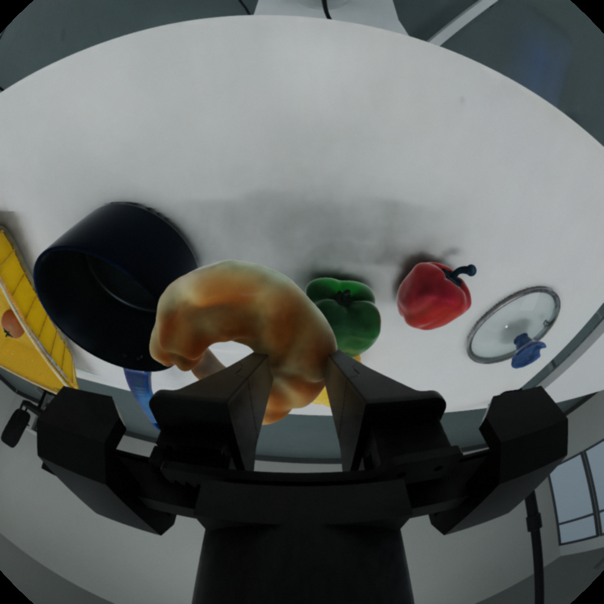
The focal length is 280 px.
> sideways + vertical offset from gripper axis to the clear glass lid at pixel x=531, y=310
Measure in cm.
It's 30.9 cm to the right and 4.5 cm down in the gripper's frame.
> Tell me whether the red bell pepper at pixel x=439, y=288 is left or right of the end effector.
Going by the photo, right.
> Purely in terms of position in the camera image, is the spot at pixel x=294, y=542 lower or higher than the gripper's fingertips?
The spot at pixel x=294, y=542 is lower in the camera image.
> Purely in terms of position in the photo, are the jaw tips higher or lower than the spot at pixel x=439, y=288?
In the photo, the jaw tips appear lower than the spot at pixel x=439, y=288.
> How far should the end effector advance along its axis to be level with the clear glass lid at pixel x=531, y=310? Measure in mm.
127 mm in the pointing direction.
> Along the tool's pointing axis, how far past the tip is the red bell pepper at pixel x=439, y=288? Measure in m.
0.074 m ahead.
